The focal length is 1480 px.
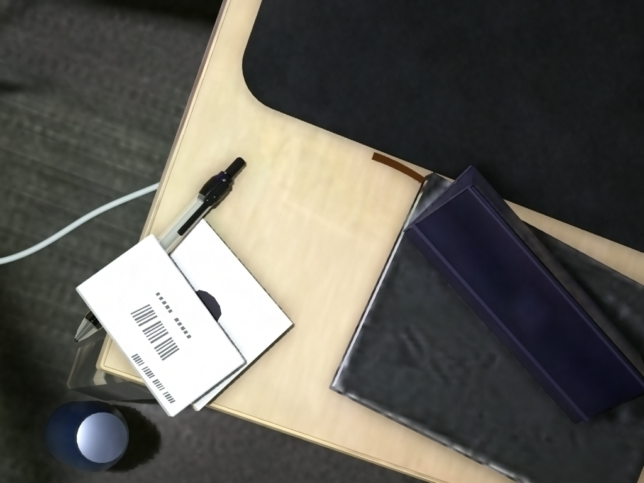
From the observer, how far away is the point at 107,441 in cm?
135.3

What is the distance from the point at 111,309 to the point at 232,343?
74mm

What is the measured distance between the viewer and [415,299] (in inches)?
34.80

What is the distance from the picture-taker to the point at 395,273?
2.895 ft

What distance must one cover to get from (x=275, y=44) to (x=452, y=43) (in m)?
0.11

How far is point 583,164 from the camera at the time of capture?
933 millimetres

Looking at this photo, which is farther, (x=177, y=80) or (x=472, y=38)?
(x=177, y=80)

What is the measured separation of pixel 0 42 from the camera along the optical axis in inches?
62.98

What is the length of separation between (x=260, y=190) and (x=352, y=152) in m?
0.06

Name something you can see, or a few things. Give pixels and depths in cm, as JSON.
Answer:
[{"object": "dark notebook", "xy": [410, 315], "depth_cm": 88.2}, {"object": "bottle", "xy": [102, 433], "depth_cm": 135.2}, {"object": "dark blue case", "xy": [517, 287], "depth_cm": 86.2}, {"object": "pen", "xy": [192, 210], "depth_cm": 85.7}]

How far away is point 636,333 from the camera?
3.016ft

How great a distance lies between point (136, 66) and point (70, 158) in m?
0.13

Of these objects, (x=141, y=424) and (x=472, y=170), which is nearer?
(x=472, y=170)

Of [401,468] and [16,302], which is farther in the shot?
[16,302]

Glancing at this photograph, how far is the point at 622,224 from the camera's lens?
3.070 feet

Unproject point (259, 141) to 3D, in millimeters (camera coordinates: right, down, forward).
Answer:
(-37, -59, 883)

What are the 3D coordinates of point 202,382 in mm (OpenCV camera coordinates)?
(-67, 79, 834)

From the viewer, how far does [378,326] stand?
0.88 meters
